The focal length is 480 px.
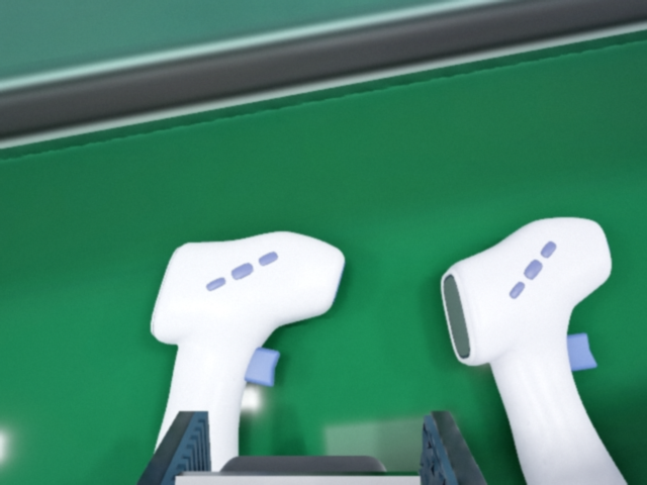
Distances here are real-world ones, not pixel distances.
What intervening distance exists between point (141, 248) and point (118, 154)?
0.06m

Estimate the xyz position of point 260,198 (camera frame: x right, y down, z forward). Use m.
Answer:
(-0.037, -0.026, 0.283)

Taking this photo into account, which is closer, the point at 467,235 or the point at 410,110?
the point at 467,235

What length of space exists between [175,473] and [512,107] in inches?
10.98

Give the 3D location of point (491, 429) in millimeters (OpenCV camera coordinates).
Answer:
(86, 95, 244)

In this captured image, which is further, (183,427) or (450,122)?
(450,122)

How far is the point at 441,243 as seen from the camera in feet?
0.90

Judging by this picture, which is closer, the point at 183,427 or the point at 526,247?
the point at 183,427

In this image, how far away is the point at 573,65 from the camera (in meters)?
0.31

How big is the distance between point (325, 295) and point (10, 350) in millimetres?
172

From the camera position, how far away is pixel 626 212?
0.28 metres

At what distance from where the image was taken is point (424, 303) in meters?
0.26

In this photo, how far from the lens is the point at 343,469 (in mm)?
62

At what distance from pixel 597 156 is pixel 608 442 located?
0.16 metres

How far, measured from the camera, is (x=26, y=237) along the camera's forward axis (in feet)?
0.90

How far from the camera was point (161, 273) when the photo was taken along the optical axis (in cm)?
26.9

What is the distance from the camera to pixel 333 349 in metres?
0.26
